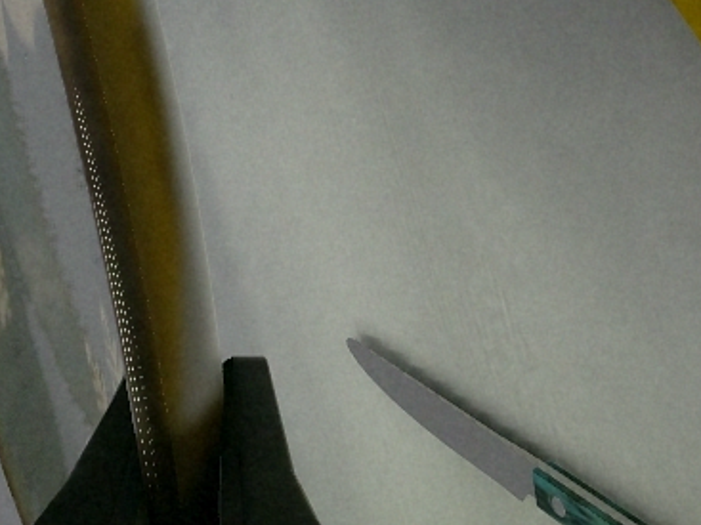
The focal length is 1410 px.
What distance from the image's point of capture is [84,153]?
0.403 feet

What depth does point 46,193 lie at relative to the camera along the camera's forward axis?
240mm

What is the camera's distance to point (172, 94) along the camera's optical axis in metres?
0.137

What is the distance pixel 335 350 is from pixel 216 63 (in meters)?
0.118

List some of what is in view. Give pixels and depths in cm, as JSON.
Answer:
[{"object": "knife", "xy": [480, 443], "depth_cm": 42.7}]

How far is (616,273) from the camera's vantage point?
1.117 ft

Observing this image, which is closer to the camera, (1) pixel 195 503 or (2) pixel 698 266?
(1) pixel 195 503

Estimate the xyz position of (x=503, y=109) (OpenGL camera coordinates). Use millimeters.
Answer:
(39, 39, -360)

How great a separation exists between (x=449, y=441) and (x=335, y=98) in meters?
0.115

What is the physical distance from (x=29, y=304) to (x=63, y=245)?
5.2 centimetres

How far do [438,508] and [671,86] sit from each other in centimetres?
22.8

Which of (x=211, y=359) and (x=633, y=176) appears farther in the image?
(x=633, y=176)

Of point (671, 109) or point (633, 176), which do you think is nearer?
point (671, 109)

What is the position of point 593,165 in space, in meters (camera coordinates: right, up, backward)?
(0.057, 0.023, -0.333)

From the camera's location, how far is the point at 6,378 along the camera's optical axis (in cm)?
29.9

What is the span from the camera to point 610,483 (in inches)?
14.85

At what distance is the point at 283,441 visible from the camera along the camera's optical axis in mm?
146

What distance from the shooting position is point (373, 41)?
0.411m
